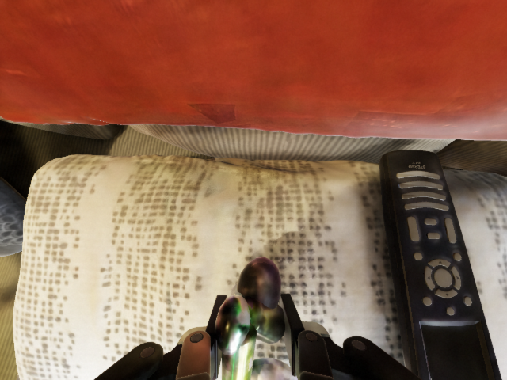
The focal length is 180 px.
the black remote control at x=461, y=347 lateral side vs the fingertips: Right
fingertips to the black remote control along approach axis: 0.005 metres
